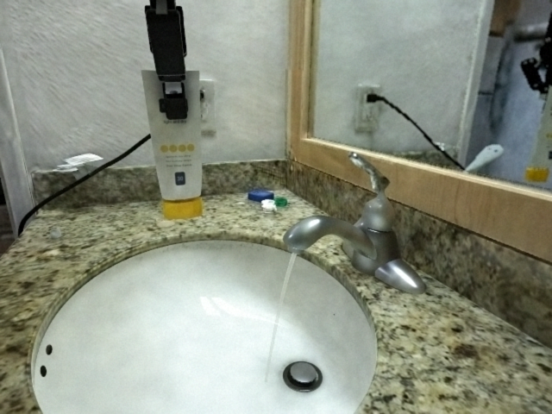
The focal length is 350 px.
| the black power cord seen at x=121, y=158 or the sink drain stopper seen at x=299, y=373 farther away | the black power cord |
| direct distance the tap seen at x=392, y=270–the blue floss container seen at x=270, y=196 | 39.2 cm |
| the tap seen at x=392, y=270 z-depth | 44.0 cm |
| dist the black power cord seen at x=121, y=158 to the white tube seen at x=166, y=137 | 34.5 cm |
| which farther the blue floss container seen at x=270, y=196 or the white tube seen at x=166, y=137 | the blue floss container |
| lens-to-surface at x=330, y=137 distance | 69.2 cm |
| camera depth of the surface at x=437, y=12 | 42.6 cm |
